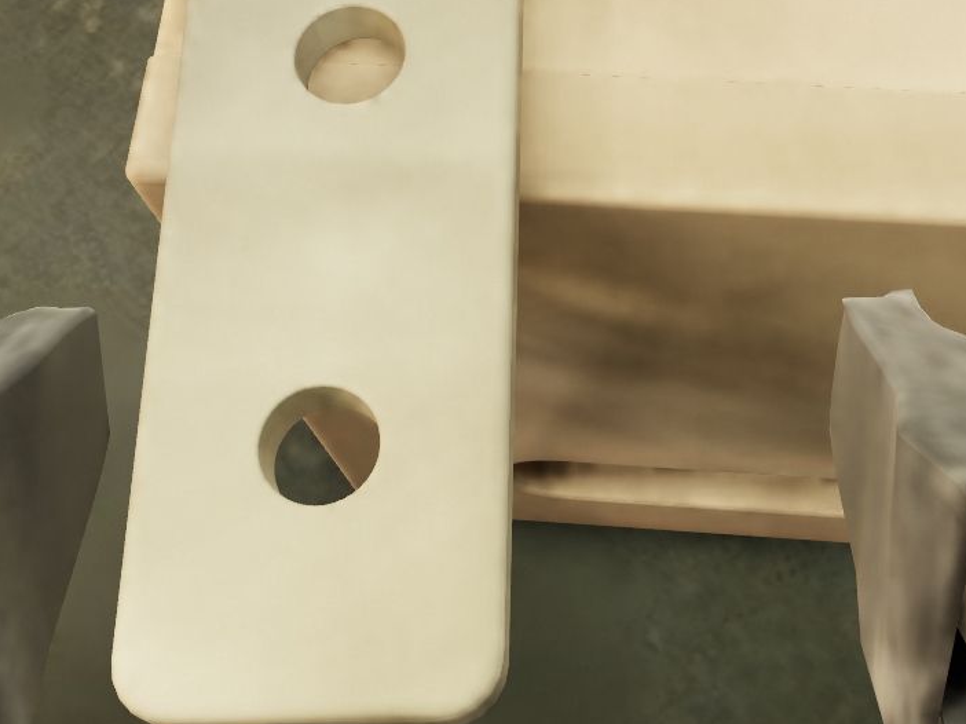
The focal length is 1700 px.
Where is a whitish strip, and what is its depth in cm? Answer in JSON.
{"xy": [264, 233], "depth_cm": 14.3}
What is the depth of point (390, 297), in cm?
14.0
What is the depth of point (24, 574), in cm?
9.8
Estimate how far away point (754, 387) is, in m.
0.196
